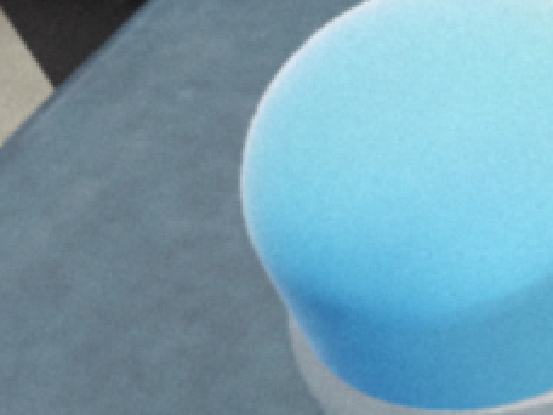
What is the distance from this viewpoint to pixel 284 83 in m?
0.108

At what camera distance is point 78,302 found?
0.310 m

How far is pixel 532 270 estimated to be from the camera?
91 millimetres

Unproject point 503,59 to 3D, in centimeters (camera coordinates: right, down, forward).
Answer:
(2.3, -1.5, 9.4)

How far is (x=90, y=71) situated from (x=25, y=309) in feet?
0.437

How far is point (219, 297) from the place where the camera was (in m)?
0.287

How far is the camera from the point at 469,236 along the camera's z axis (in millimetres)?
90

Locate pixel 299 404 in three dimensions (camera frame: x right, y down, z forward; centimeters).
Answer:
(0.6, 5.0, 24.9)

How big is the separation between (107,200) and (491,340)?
260 mm

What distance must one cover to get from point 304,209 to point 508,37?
0.089 ft

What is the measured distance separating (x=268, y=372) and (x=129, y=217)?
0.095m

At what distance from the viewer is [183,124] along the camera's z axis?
0.360m

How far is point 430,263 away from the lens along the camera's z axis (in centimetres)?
9.2

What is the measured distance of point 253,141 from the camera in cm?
10.9

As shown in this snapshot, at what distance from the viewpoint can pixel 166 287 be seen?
0.982ft

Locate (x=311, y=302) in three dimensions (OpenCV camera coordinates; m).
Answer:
(0.004, 0.010, 0.102)
